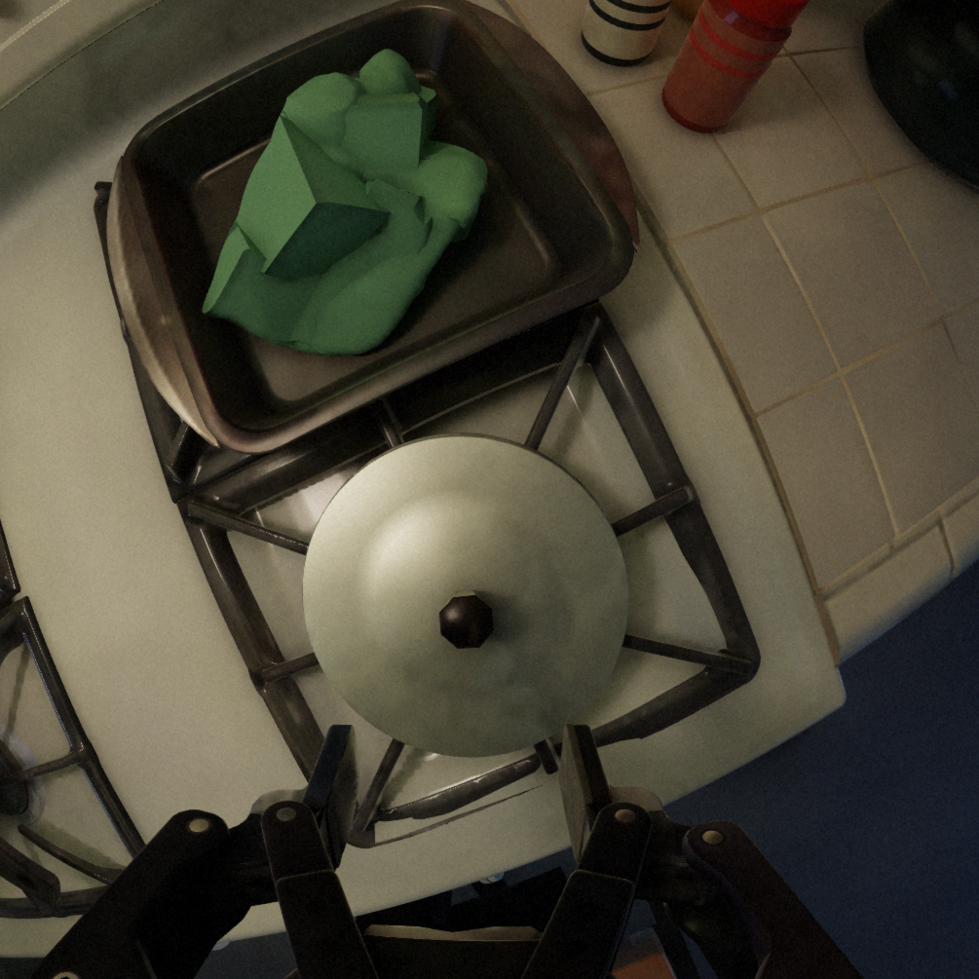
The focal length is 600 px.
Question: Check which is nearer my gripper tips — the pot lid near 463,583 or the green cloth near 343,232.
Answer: the pot lid

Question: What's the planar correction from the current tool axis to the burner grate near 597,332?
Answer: right by 6.9 centimetres, then up by 12.3 centimetres

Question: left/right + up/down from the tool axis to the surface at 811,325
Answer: right by 20.0 centimetres, then up by 13.6 centimetres

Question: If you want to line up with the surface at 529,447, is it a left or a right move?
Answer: right

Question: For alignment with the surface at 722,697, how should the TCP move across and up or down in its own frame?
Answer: right by 14.4 centimetres, then down by 7.3 centimetres

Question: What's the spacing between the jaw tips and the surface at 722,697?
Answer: 20.8 centimetres

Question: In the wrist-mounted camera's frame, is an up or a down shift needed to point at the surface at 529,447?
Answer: up

